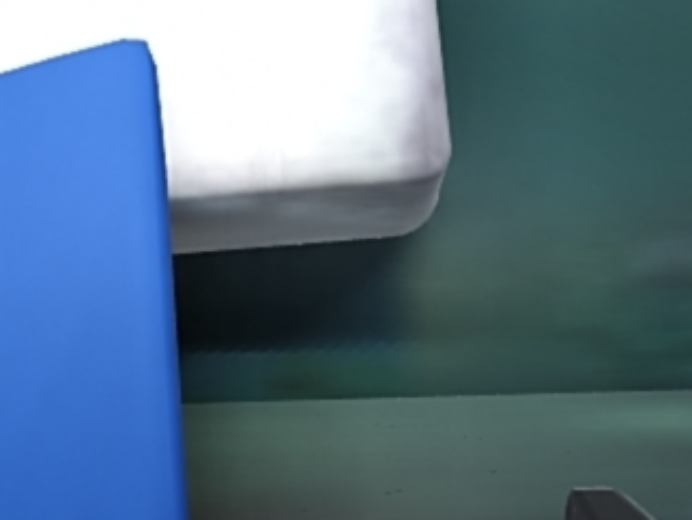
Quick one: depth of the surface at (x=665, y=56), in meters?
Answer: 0.213 meters
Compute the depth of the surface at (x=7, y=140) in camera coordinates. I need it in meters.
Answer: 0.177 meters
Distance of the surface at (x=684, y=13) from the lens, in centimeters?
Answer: 21.4 centimeters
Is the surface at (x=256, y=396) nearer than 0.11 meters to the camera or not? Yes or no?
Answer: No
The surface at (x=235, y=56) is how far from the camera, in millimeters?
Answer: 181 millimeters
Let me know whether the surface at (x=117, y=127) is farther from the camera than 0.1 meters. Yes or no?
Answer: Yes
